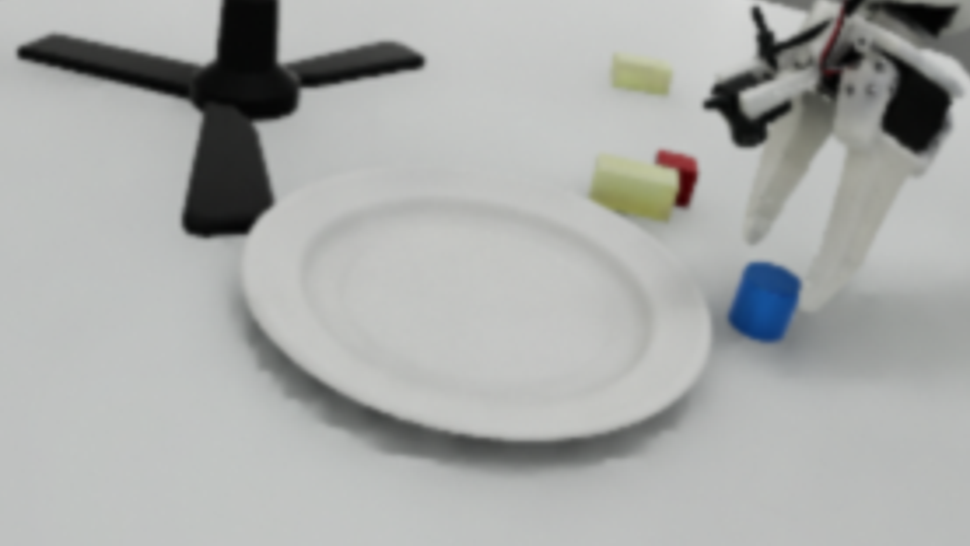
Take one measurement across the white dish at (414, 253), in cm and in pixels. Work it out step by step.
Actual span ≈ 16.5 cm
Edge pixels: (242, 256), (710, 349)
Apparent span = √((710 - 242)² + (349 - 256)²) = 477 px
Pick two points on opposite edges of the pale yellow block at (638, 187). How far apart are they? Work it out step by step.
Actual span ≈ 4.0 cm
Edge pixels: (592, 176), (675, 197)
Apparent span = √((675 - 592)² + (197 - 176)²) = 86 px
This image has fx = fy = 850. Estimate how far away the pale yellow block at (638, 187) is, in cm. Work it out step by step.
Depth = focal length × actual span / apparent span = 850 × 4.0 / 86 = 39.5 cm
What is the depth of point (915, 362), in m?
0.29
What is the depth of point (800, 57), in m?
0.28
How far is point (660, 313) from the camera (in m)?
0.30
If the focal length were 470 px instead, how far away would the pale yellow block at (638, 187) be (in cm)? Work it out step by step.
Depth = focal length × actual span / apparent span = 470 × 4.0 / 86 = 21.9 cm
